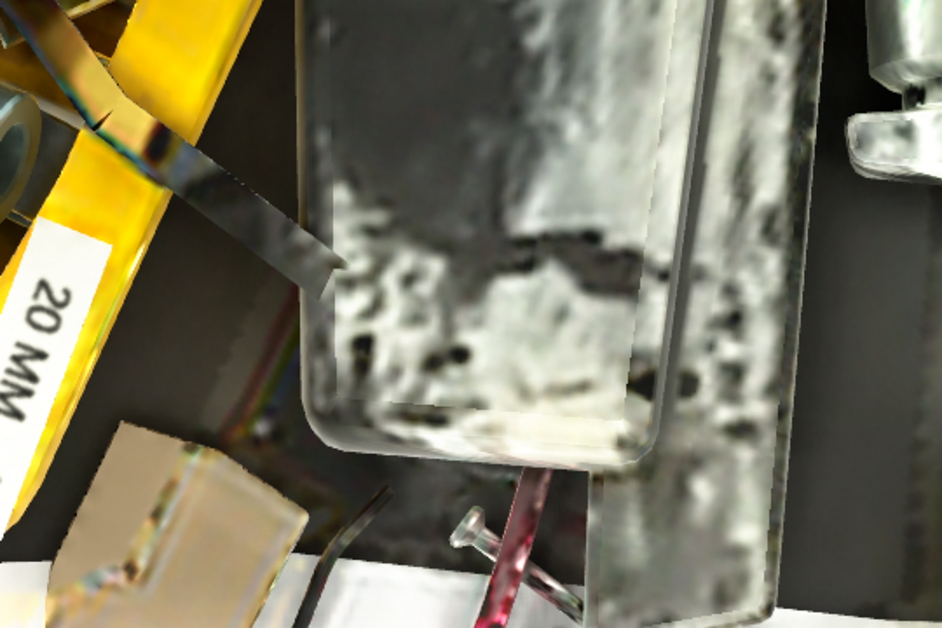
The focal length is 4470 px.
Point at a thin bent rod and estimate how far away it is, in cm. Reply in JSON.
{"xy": [327, 567], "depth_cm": 63.6}
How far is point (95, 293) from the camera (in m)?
0.600
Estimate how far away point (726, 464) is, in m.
0.606
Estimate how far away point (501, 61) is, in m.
0.605
